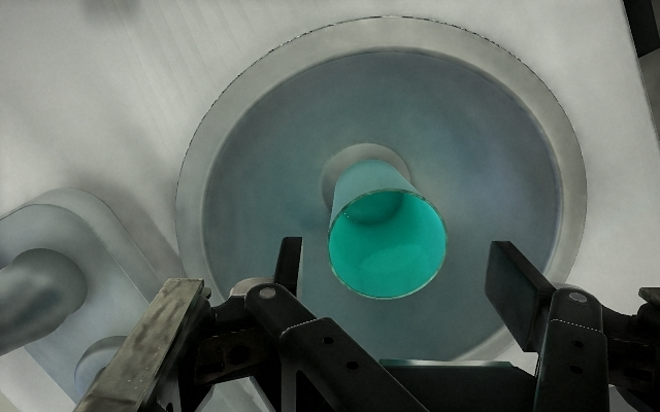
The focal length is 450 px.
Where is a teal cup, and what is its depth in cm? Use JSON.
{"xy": [392, 260], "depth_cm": 21.4}
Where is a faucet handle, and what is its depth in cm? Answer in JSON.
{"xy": [58, 288], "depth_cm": 15.8}
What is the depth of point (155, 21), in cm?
15.7
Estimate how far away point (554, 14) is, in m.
0.160
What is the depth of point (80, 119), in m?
0.168
